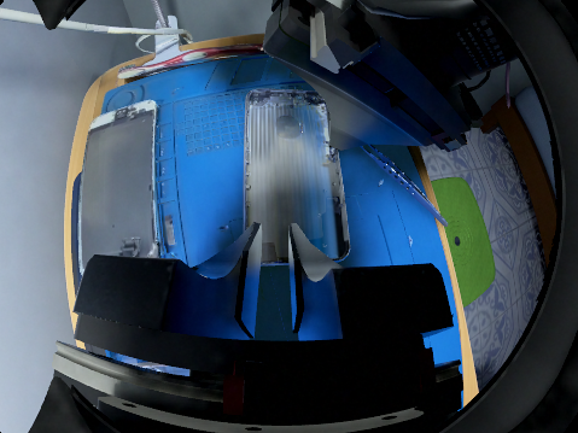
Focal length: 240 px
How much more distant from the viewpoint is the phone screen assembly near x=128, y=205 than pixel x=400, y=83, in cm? 9.0 centimetres
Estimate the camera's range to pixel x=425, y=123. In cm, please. 9.0 centimetres
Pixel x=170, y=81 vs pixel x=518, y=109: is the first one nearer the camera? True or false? True
